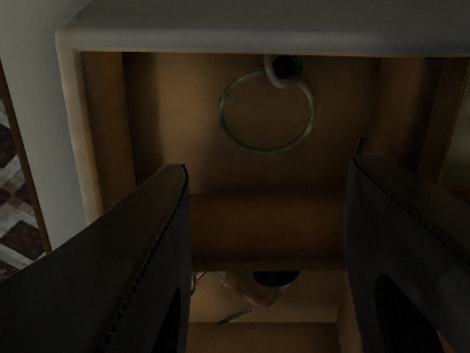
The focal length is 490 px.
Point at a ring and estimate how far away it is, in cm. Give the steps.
Position in the image: (277, 70)
Edges: (218, 104), (316, 104)
Size in the image = 316 - 218 = 98 px
Actual size: about 1.8 cm
Depth = focal length * actual size / size in the image = 490 * 1.8 / 98 = 9.0 cm
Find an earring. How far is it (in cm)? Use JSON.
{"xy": [280, 282], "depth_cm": 10.6}
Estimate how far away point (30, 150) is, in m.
0.10
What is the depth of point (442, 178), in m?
0.10
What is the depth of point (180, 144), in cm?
9.6
